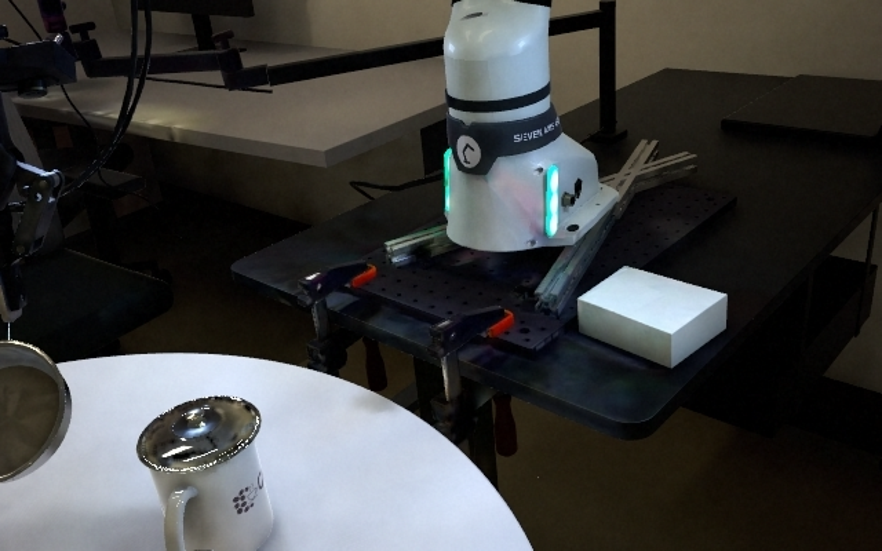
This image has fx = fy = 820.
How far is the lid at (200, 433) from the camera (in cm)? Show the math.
Real size ≈ 9.5 cm
Opposite edges: (137, 455), (260, 414)
Size in the image = √((260 − 137)² + (455 − 414)²) = 130 px
Distance from the camera = focal length × real size ÷ size in the image = 820 × 9.5 ÷ 130 = 59.9 cm
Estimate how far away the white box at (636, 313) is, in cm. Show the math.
Real size ≈ 13.5 cm
Opposite edges: (579, 297), (716, 336)
Size in the image = √((716 − 579)² + (336 − 297)²) = 142 px
Distance from the camera = focal length × real size ÷ size in the image = 820 × 13.5 ÷ 142 = 78.0 cm
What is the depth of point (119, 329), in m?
1.595
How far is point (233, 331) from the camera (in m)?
2.489
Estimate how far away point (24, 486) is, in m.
0.754
